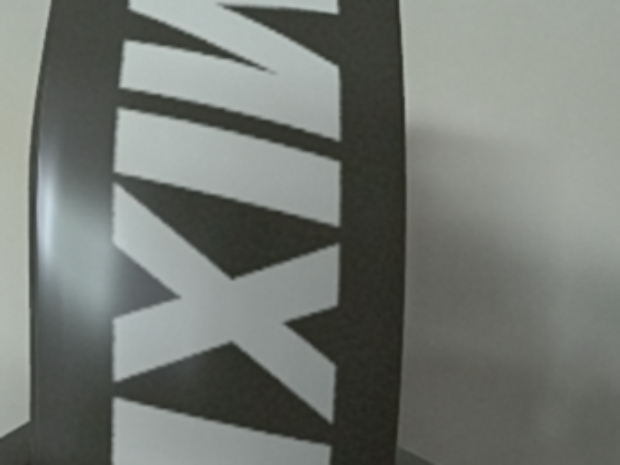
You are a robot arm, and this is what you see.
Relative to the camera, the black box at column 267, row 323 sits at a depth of 74 mm.
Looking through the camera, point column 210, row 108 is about 75 mm away.
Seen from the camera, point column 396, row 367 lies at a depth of 79 mm.
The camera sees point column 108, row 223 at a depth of 72 mm.
